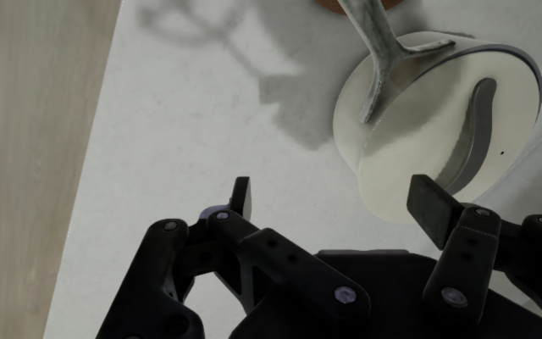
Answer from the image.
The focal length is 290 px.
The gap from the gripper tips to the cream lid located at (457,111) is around 19.2cm.
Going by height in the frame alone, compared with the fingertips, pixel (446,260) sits lower.
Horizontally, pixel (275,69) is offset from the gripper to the left.
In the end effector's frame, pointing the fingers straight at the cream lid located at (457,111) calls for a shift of 14.6cm right and 1.5cm up.
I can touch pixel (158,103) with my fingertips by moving 16.1cm left, 1.2cm up and 17.6cm forward.
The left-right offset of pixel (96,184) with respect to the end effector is 25.6cm left.
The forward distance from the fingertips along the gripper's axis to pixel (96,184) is 17.3cm.
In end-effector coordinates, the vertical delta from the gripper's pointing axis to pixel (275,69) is 4.7cm up.
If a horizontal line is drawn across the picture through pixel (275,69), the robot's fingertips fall below it.
